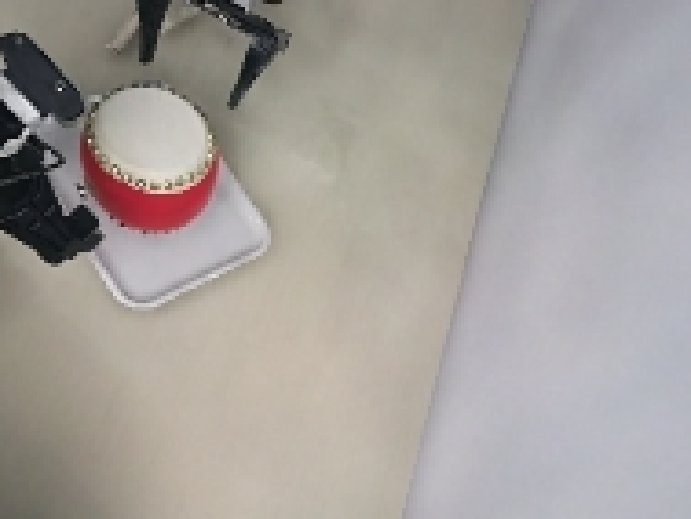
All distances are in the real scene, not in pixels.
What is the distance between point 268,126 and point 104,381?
1.287 feet

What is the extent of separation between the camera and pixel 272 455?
1.837 ft

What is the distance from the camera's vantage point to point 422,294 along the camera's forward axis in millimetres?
722

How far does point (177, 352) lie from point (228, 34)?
0.460 metres

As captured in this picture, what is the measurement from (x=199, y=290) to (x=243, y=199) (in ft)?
0.420

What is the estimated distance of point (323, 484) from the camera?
0.563 metres

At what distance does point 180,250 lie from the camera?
24.88 inches

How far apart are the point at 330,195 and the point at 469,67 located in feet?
1.210

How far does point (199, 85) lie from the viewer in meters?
0.753

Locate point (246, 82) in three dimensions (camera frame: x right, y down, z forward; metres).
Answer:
(-0.111, -0.181, 0.636)

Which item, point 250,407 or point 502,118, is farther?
point 502,118

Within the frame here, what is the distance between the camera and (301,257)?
68.6 cm

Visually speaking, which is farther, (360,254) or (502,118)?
(502,118)

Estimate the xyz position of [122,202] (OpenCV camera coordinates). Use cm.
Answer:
(-22.3, -4.9, 55.7)

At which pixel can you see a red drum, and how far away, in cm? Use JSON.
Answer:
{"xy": [148, 133], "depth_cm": 56.0}

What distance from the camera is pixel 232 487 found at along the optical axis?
1.740 ft

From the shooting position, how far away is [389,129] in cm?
83.4
